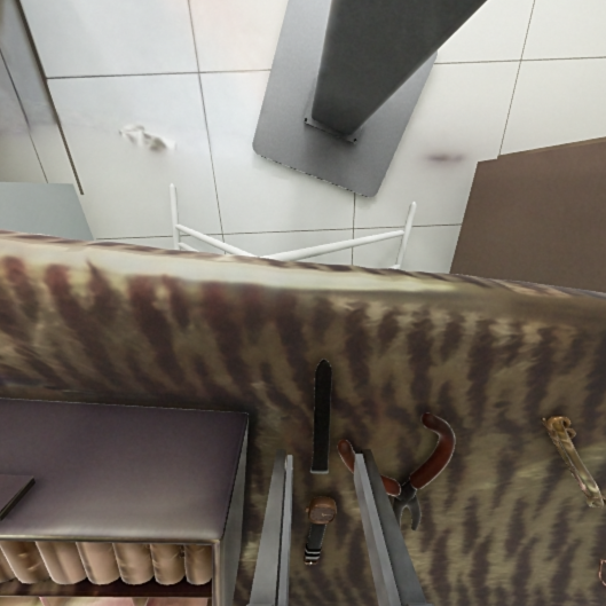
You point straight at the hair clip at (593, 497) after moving 177 mm to the right and 69 mm down.
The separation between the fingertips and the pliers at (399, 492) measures 105 mm.
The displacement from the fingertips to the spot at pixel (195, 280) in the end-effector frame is 60 mm to the left, 77 mm up and 27 mm forward.
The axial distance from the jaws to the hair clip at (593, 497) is 33 mm.
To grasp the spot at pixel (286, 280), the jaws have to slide left.
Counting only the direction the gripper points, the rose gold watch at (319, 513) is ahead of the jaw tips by 47 mm.
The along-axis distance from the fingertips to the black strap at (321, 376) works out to 31 mm.
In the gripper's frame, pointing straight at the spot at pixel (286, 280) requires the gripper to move up.
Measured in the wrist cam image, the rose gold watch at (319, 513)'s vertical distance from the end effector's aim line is 105 mm down.
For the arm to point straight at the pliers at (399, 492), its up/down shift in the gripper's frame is 77 mm down.
